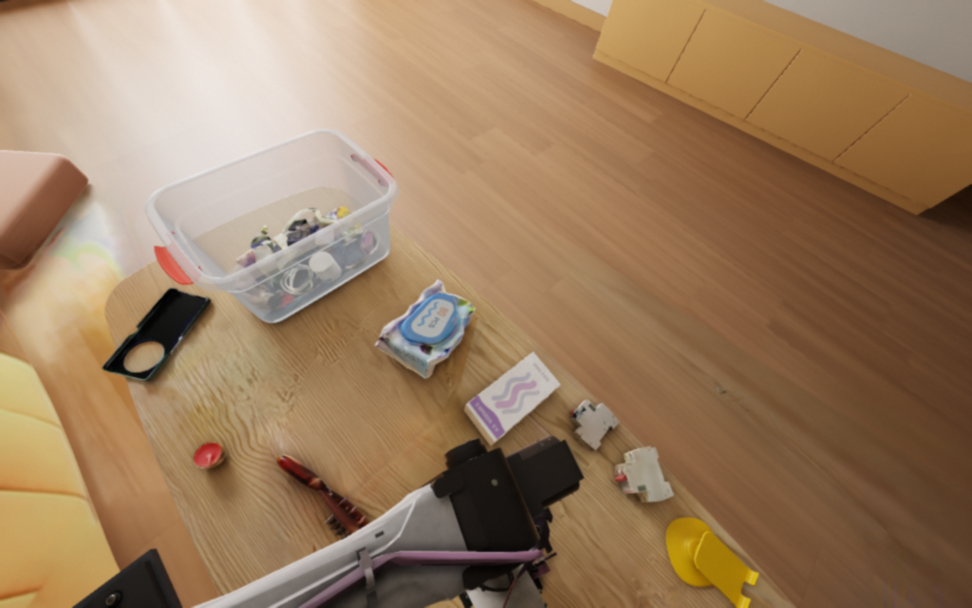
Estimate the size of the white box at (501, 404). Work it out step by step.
True span ≈ 15.9 cm
Endpoints: (476, 426), (546, 368)
Apparent span = √((546 − 476)² + (426 − 368)²) = 91 px
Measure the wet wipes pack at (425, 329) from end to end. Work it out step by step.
True span ≈ 15.9 cm
Endpoints: (399, 362), (454, 294)
Apparent span = √((454 − 399)² + (362 − 294)²) = 87 px
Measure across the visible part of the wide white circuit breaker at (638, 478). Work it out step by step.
True span ≈ 6.9 cm
Endpoints: (621, 485), (661, 470)
Apparent span = √((661 − 621)² + (485 − 470)²) = 43 px
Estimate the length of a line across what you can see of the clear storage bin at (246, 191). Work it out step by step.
True span ≈ 27.8 cm
Endpoints: (251, 153), (308, 304)
Apparent span = √((308 − 251)² + (304 − 153)²) = 161 px
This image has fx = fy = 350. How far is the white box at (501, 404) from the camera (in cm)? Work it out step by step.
Distance from the camera = focal length × true span / apparent span = 350 × 15.9 / 91 = 61.2 cm
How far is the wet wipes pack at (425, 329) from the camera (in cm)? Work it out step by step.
Distance from the camera = focal length × true span / apparent span = 350 × 15.9 / 87 = 64.0 cm
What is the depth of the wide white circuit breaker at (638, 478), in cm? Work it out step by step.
Distance from the camera = focal length × true span / apparent span = 350 × 6.9 / 43 = 56.2 cm
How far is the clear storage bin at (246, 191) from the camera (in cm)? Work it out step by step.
Distance from the camera = focal length × true span / apparent span = 350 × 27.8 / 161 = 60.4 cm
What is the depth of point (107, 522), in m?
0.80
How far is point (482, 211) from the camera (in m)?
1.45
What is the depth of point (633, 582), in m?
0.51
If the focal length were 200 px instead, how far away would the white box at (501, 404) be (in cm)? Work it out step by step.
Distance from the camera = focal length × true span / apparent span = 200 × 15.9 / 91 = 34.9 cm
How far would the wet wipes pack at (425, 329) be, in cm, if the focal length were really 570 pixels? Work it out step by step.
Distance from the camera = focal length × true span / apparent span = 570 × 15.9 / 87 = 104.2 cm
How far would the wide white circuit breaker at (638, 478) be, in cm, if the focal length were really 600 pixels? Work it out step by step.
Distance from the camera = focal length × true span / apparent span = 600 × 6.9 / 43 = 96.3 cm
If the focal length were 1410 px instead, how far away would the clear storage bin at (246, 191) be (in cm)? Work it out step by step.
Distance from the camera = focal length × true span / apparent span = 1410 × 27.8 / 161 = 243.5 cm
